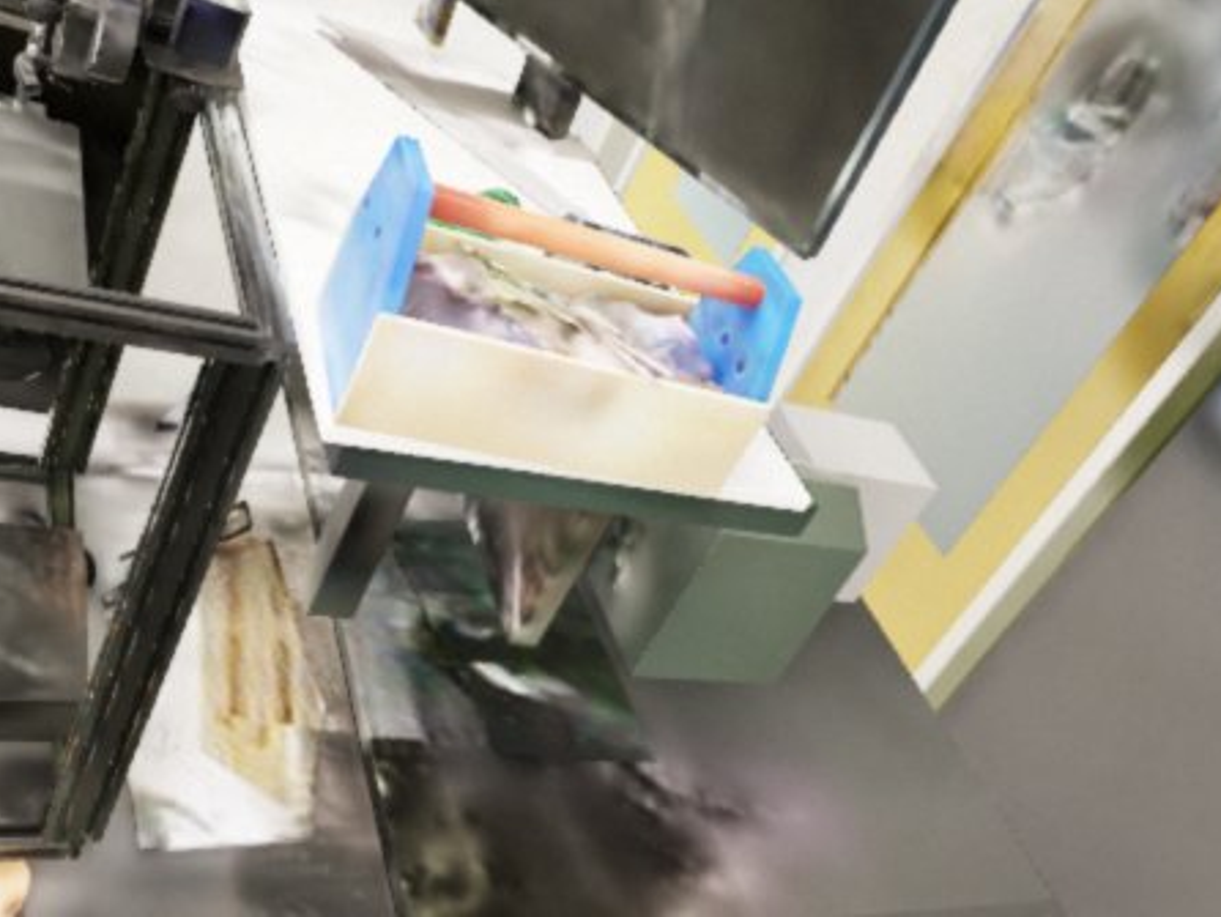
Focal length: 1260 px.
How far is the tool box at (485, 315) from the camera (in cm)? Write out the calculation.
Actual size ~ 26.2 cm
Edge pixels: (328, 266), (766, 403)
Size in pixels = sqrt((766 - 328)**2 + (403 - 266)**2) = 459 px
Distance from the camera = focal length * actual size / size in pixels = 1260 * 26.2 / 459 = 71.9 cm
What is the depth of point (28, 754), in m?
0.93
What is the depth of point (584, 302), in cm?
75.9
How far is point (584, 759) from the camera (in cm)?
122.1
